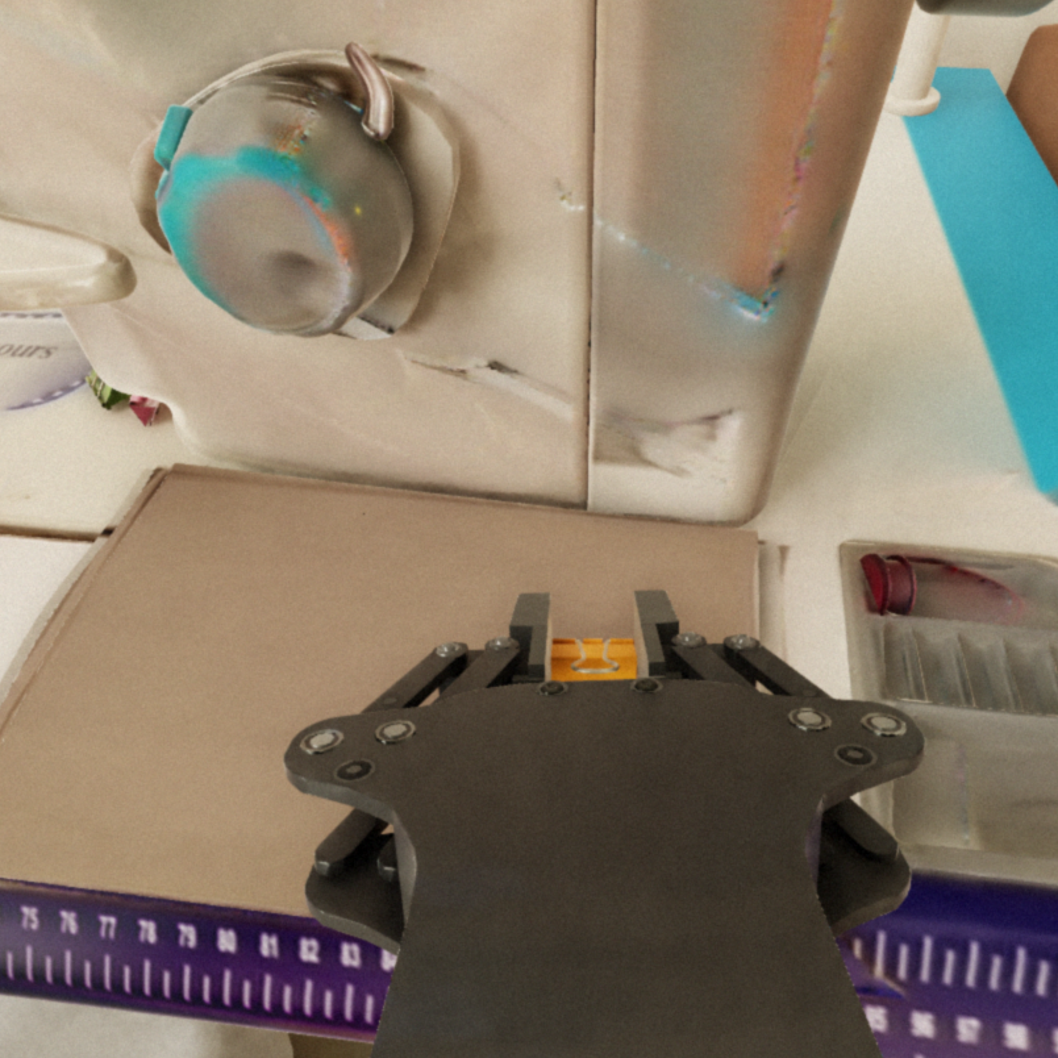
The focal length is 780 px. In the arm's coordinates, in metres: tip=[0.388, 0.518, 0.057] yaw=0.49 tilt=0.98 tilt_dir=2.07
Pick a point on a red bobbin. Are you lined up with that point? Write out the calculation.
Red bobbin: at (894, 586)
Going straight down, the gripper lands at: (591, 681)
Error right in the picture ~ 0.087 m
Error up in the picture ~ 0.031 m
Picture right, in the arm's axes = (cos(yaw), sin(yaw)) = (cos(0.49), sin(0.49)) = (0.882, 0.471)
Picture up, in the arm's axes = (-sin(yaw), cos(yaw)) = (-0.471, 0.882)
Move = error right * picture right + error up * picture up = 0.087 * (0.882, 0.471) + 0.031 * (-0.471, 0.882) = (0.062, 0.068) m
New position = tip + move = (0.388, 0.518) + (0.062, 0.068) = (0.450, 0.586) m
Length of the move = sqrt(0.062**2 + 0.068**2) = 0.092 m
Lined up (within 0.02 m)? 0.092 >= 0.02, so no
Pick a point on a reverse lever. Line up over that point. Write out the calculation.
Reverse lever: at (86, 271)
Going straight down, the gripper lands at: (591, 681)
Error right in the picture ~ -0.107 m
Error up in the picture ~ 0.047 m
Picture right, in the arm's axes = (cos(yaw), sin(yaw)) = (cos(0.49), sin(0.49)) = (0.882, 0.471)
Picture up, in the arm's axes = (-sin(yaw), cos(yaw)) = (-0.471, 0.882)
Move = error right * picture right + error up * picture up = -0.107 * (0.882, 0.471) + 0.047 * (-0.471, 0.882) = (-0.117, -0.009) m
New position = tip + move = (0.388, 0.518) + (-0.117, -0.009) = (0.271, 0.509) m
Length of the move = sqrt((-0.117)**2 + (-0.009)**2) = 0.117 m
Lined up before the move (within 0.02 m)? 0.117 >= 0.02, so no
